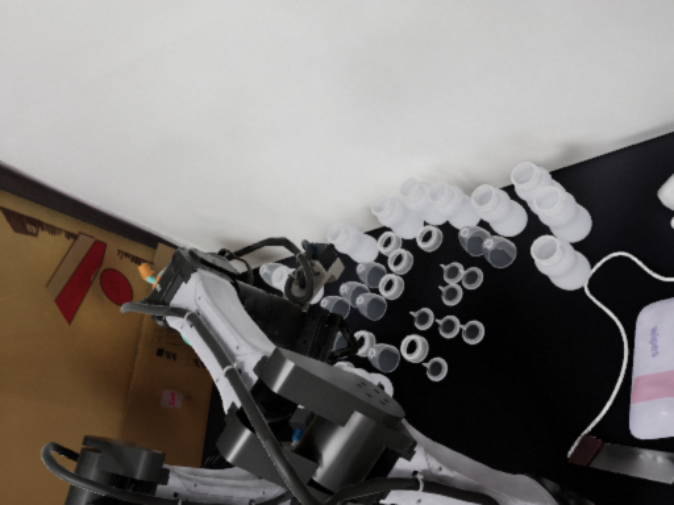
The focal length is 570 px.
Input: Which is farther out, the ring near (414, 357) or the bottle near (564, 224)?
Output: The ring
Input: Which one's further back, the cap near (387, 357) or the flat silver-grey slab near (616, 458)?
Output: The cap
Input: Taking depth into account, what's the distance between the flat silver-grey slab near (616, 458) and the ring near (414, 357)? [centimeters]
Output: 31.2 centimeters
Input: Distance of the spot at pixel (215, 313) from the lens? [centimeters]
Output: 51.6 centimeters
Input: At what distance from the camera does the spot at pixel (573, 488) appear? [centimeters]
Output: 69.1 centimeters
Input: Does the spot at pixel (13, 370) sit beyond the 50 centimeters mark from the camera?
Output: Yes
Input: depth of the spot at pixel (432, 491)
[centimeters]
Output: 46.4 centimeters
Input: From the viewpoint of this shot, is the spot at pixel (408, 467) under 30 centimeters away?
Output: No
